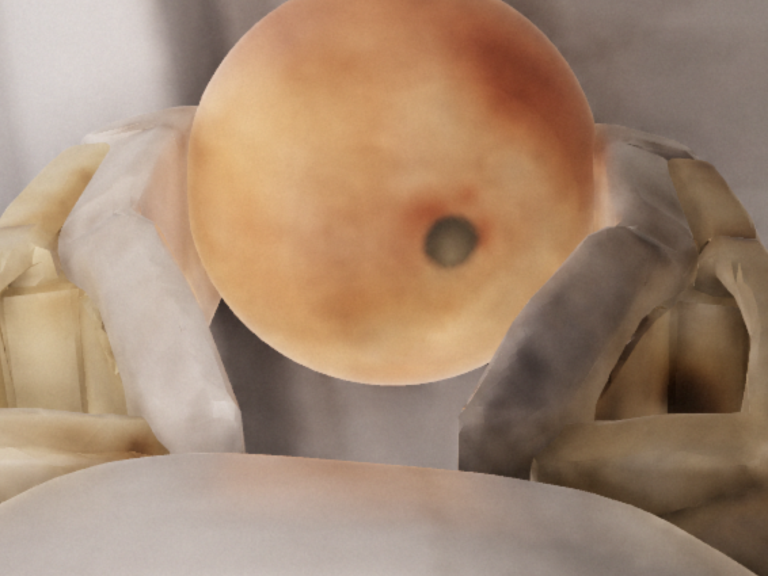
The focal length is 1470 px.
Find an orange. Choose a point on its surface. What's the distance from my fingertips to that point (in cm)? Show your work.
Where the fingertips would meet: pixel (399, 178), depth ~ 21.0 cm
Orange: pixel (330, 237), depth ~ 17.1 cm
Forward = object depth - fingertip depth = 17.1 - 21.0 = -3.9 cm
Right of the fingertips ~ -0.6 cm
Down from the fingertips ~ 0.5 cm
Total distance = sqrt(forward**2 + right**2 + down**2) = sqrt((-3.9)**2 + (-0.6)**2 + 0.5**2) = 4.0 cm
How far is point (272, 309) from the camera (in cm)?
18.0
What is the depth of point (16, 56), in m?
0.239
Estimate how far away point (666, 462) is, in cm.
12.2
